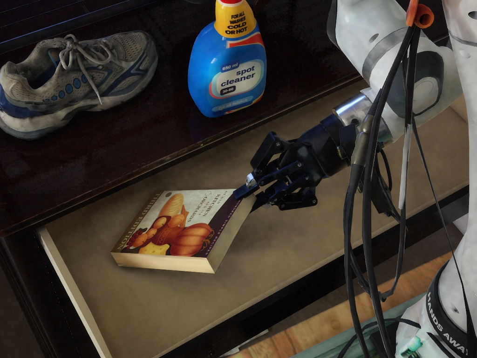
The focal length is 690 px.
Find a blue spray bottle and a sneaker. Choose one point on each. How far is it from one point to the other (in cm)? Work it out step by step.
Blue spray bottle: pixel (222, 78), depth ≈ 101.0 cm
Sneaker: pixel (43, 92), depth ≈ 99.2 cm
Difference across the image ≈ 25.8 cm
Depth difference = 101.0 - 99.2 = 1.8 cm
Total distance = √(difference across the image² + depth difference²) = √(25.8² + 1.8²) = 25.9 cm
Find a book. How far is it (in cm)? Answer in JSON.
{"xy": [207, 225], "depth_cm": 97.0}
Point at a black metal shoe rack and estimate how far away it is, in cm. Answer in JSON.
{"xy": [45, 32], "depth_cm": 97.0}
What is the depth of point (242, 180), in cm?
116.1
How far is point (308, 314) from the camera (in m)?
1.749
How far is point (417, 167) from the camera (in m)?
1.194
